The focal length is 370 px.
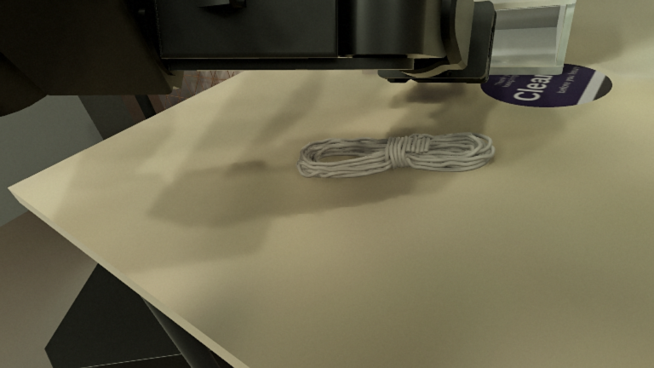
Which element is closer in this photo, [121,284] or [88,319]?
[88,319]

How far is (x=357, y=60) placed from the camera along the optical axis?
21.8 centimetres

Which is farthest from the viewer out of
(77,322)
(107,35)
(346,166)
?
(77,322)

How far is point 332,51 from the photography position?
21.0 centimetres

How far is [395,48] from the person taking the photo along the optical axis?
212 millimetres

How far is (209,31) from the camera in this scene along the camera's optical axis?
0.670ft

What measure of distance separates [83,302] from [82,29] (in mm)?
954

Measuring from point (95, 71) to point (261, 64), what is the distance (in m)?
0.094

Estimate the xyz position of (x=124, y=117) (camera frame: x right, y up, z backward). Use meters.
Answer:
(-0.385, 0.127, -0.705)

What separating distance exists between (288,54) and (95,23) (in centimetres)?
9.6

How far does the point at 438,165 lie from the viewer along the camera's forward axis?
0.939 feet

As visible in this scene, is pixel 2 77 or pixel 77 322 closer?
pixel 2 77

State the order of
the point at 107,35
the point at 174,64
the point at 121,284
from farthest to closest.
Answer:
the point at 121,284, the point at 174,64, the point at 107,35

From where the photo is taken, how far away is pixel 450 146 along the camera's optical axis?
0.307 meters

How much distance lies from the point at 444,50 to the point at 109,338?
2.947 feet

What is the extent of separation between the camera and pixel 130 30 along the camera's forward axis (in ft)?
0.612

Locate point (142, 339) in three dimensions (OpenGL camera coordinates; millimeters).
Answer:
(-398, -335, -800)

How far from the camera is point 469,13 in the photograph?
0.971ft

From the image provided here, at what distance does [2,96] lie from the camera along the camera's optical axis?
22.9 cm

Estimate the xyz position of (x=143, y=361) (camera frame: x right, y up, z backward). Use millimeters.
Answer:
(-377, -365, -762)

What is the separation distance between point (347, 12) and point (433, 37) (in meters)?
0.064

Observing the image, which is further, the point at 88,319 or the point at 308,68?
the point at 88,319

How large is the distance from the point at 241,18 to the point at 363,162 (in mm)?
145
